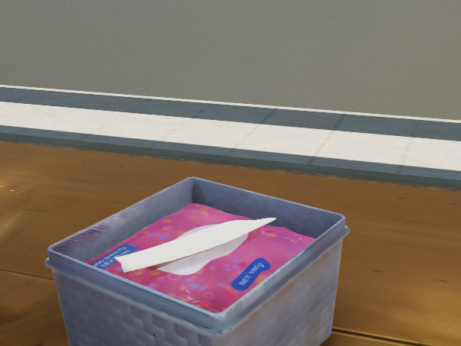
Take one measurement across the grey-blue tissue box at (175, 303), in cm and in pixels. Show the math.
Actual size: about 17.0 cm
Endpoints: (52, 272), (323, 341)
Apparent size = sqrt((323 - 52)^2 + (341 - 272)^2) = 280 px
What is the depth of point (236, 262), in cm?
36.8
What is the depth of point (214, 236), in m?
0.366
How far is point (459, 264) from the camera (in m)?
0.507
